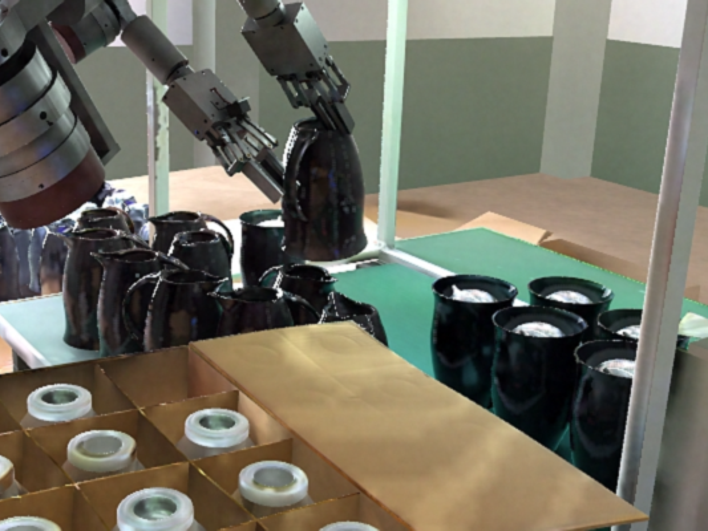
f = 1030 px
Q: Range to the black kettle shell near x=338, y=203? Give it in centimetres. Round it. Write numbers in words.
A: One hundred forty-six centimetres
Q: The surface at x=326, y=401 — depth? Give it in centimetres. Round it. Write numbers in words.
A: One hundred one centimetres
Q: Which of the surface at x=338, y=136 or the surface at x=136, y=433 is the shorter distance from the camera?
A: The surface at x=136, y=433
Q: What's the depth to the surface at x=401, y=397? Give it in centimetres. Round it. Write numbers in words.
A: One hundred five centimetres
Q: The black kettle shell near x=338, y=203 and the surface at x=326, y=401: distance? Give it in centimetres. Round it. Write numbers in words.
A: Fifty centimetres
